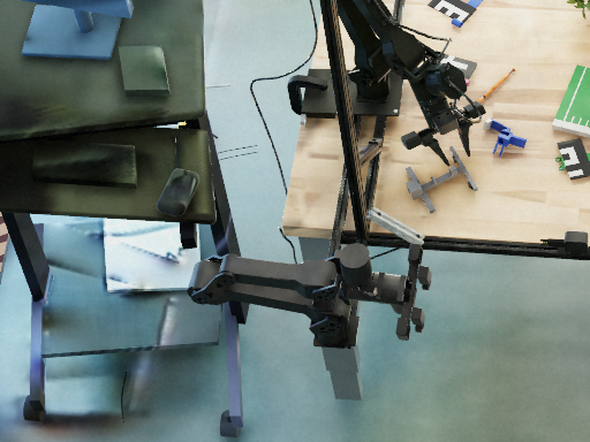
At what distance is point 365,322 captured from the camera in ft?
16.023

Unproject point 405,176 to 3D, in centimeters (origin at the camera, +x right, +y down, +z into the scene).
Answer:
(23.1, -9.3, 414.7)

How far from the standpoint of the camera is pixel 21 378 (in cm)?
491.3

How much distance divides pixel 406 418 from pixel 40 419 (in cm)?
88.8

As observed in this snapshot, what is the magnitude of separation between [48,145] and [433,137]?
2.697ft

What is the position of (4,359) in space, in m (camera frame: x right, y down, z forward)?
(-0.728, 0.348, 4.951)

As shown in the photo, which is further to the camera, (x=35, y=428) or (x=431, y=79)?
(x=35, y=428)

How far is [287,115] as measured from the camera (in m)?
5.289

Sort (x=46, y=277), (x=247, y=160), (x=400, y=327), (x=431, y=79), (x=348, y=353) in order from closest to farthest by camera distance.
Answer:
(x=400, y=327)
(x=431, y=79)
(x=348, y=353)
(x=46, y=277)
(x=247, y=160)

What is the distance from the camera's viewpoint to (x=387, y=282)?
372.0 cm

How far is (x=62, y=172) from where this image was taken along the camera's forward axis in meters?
4.186

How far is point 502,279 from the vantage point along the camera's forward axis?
4.909 metres

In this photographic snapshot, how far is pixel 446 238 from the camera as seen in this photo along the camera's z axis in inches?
159.20

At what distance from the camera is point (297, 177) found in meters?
4.179

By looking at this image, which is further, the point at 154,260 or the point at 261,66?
the point at 261,66

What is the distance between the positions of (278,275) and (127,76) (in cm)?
67.4

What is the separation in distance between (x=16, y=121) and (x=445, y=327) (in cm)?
125.6
